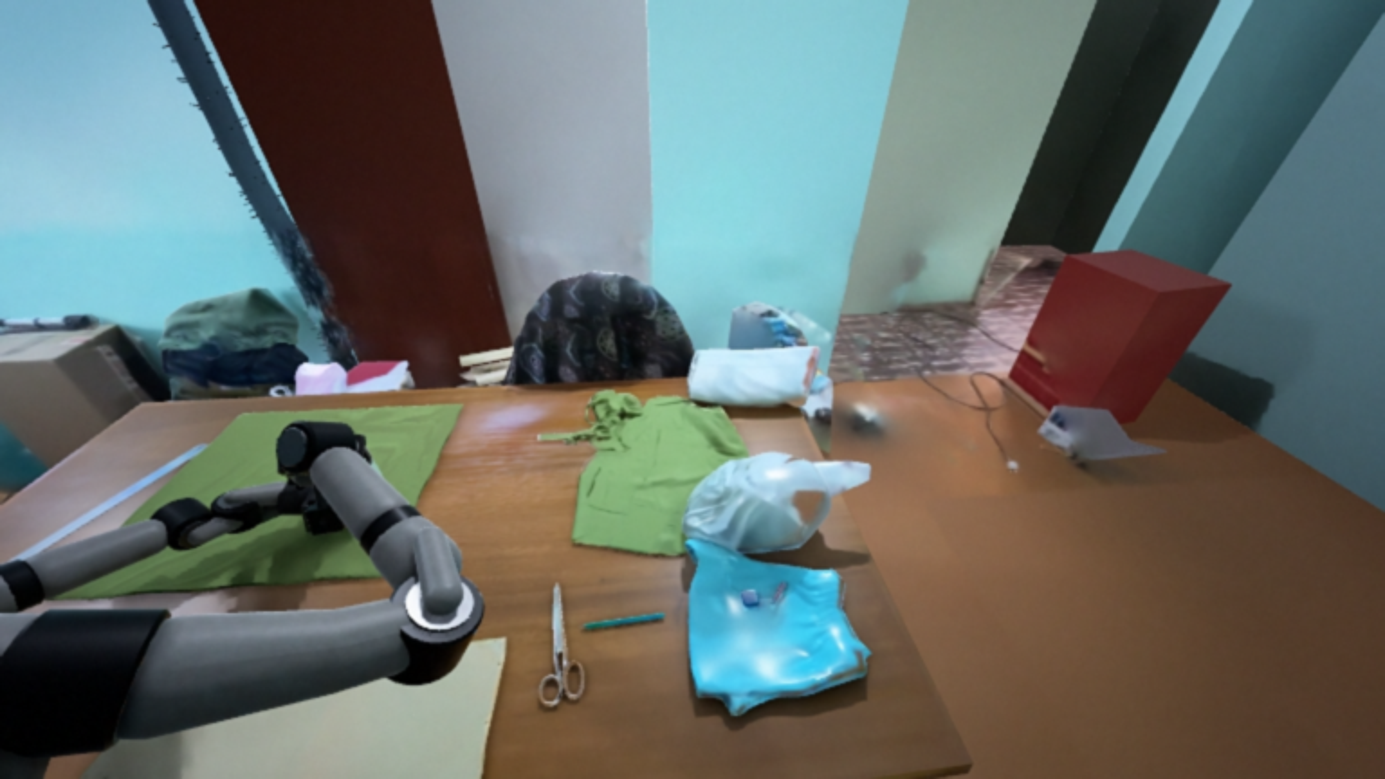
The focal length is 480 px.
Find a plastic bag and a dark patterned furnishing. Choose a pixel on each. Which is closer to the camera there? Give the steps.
Plastic bag: pixel (783, 511), depth ≈ 77.1 cm
Dark patterned furnishing: pixel (599, 316), depth ≈ 120.6 cm
Compare the depths: 77.1 < 120.6
Answer: plastic bag
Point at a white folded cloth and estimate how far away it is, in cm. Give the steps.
Location: (727, 386)
Edges: (688, 376), (814, 376)
Apparent span = 814 - 688 = 126 px
True span ≈ 31.4 cm
Depth = focal length * true span / apparent span = 480 * 31.4 / 126 = 119.6 cm
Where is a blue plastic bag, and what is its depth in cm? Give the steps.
Location: (788, 637)
Edges: (689, 628), (848, 622)
Apparent span = sqrt((848 - 689)^2 + (628 - 622)^2) = 159 px
True span ≈ 23.9 cm
Depth = focal length * true span / apparent span = 480 * 23.9 / 159 = 72.2 cm
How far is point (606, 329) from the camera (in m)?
1.223
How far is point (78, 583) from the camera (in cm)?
63.3
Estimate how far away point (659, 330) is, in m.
1.252
